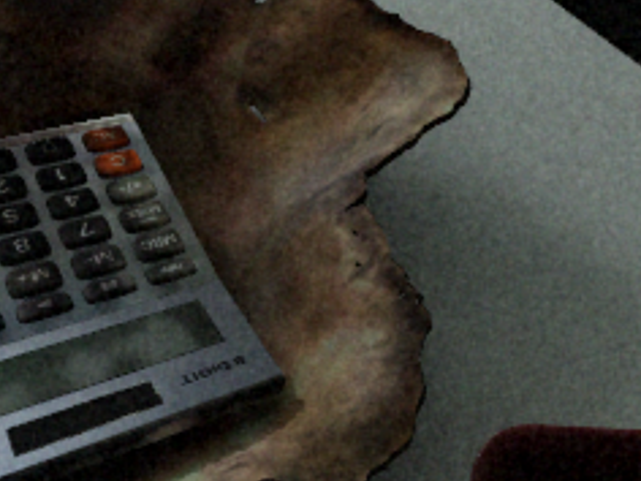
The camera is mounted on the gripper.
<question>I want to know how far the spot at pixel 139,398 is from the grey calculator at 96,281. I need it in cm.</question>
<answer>5</answer>
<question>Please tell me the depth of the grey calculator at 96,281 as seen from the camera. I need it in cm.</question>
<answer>31</answer>
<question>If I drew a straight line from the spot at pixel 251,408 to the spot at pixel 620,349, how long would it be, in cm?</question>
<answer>12</answer>
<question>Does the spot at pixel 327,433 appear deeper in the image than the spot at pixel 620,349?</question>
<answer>No.</answer>
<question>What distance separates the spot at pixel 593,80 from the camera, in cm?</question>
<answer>42</answer>
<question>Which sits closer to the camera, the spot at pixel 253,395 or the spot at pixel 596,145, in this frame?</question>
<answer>spot at pixel 253,395</answer>
